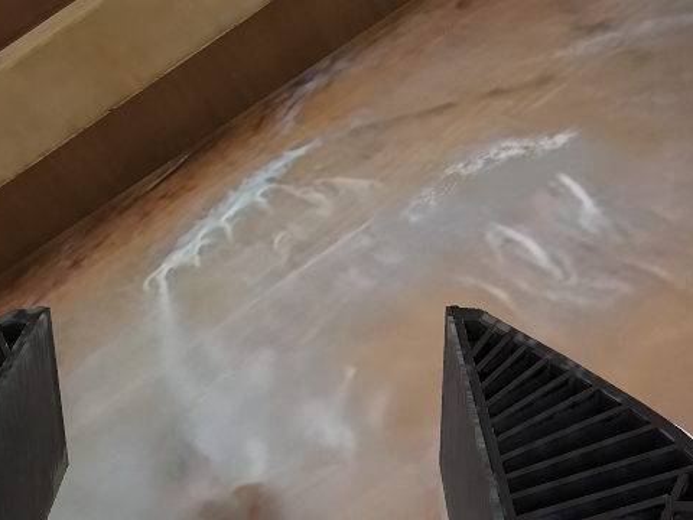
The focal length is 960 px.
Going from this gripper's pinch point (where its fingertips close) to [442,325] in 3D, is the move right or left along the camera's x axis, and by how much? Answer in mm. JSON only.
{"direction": "right", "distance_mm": 45}

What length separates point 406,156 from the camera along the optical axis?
1.279 ft

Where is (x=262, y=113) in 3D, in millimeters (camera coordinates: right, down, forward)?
(-41, -71, 462)

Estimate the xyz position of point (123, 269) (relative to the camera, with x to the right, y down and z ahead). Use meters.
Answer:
(-0.099, 0.004, 0.424)

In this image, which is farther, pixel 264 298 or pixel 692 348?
pixel 264 298

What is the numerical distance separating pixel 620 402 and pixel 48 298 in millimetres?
366

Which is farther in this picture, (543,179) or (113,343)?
(113,343)

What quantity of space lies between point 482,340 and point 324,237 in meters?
0.258

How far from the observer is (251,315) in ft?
1.197

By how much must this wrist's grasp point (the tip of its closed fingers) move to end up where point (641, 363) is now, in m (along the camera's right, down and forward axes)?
(0.098, 0.014, 0.138)

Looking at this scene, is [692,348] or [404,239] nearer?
[692,348]

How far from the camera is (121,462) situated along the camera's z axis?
1.120 feet

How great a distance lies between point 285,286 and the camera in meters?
0.368

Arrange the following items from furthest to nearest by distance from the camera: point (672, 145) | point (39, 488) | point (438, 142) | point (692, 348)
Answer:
1. point (438, 142)
2. point (672, 145)
3. point (692, 348)
4. point (39, 488)

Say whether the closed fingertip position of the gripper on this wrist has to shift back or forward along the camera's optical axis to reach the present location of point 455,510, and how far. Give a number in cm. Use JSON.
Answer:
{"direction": "back", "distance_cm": 1.7}

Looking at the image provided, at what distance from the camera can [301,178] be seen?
1.350 feet

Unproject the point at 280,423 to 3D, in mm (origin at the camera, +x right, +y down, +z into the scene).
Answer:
(-22, 55, 321)

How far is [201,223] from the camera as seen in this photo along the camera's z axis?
0.422 meters

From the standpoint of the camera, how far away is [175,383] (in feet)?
1.174

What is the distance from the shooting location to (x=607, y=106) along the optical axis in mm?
358

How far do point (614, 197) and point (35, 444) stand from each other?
0.245 metres

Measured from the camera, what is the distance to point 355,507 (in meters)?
0.286

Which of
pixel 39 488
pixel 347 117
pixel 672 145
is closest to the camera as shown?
pixel 39 488

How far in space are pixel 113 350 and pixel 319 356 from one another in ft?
0.330

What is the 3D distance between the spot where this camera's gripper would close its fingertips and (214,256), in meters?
0.266

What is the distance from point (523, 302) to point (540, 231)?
0.031m

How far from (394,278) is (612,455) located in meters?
0.243
